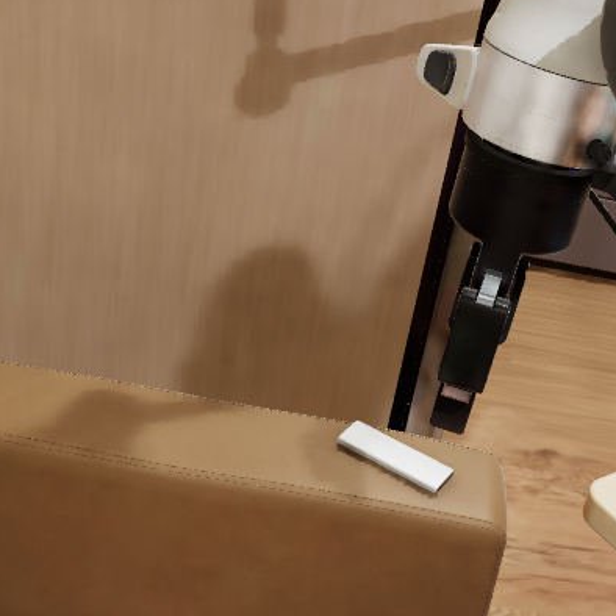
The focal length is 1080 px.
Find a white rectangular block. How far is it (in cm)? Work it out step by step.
Position in the image: (407, 468)
Edge pixels: (345, 430), (446, 483)
Apparent span = √((446 - 345)² + (483 - 430)²) = 114 px
Physical span ≈ 9.3 cm
Depth = focal length · physical span / apparent span = 1080 · 9.3 / 114 = 88.1 cm
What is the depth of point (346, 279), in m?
1.313
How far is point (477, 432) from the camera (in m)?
2.111
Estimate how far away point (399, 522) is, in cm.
82.4
